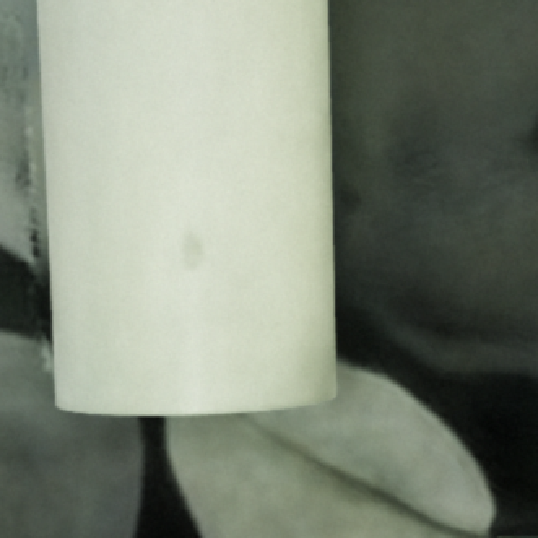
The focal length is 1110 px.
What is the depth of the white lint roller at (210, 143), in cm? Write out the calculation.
Physical size ≈ 5.8 cm
Edges: (44, 148), (331, 141)
Apparent size = √((331 - 44)² + (148 - 141)²) = 287 px
Distance from the camera = focal length · physical size / apparent size = 1110 · 5.8 / 287 = 22.4 cm
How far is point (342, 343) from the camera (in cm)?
26.4
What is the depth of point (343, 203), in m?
0.26
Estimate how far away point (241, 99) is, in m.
0.21
